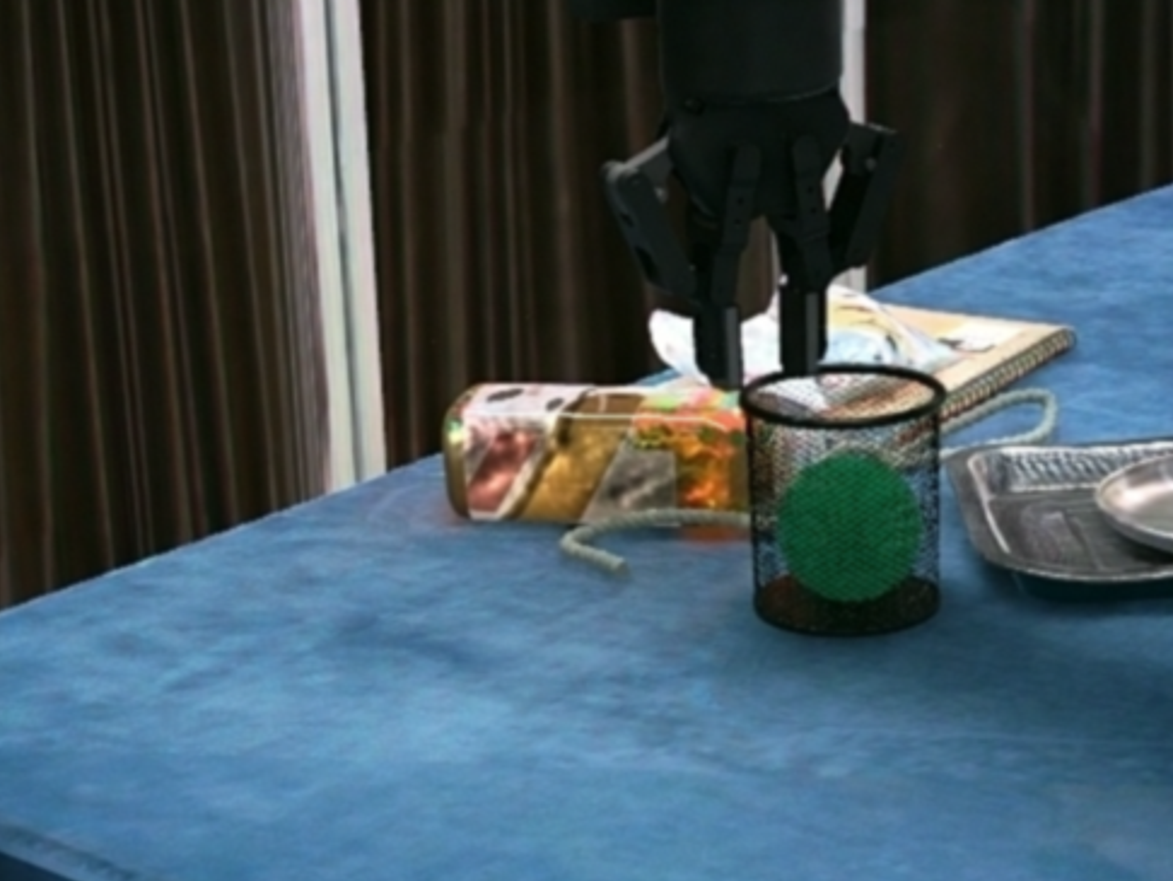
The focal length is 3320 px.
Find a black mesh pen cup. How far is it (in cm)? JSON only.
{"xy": [836, 621], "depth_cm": 140.6}
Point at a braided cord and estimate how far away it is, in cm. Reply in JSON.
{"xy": [592, 556], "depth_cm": 150.8}
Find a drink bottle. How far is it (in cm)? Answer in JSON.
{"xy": [609, 438], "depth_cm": 154.1}
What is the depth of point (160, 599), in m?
1.49
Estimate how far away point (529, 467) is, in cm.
155.4
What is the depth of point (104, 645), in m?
1.44
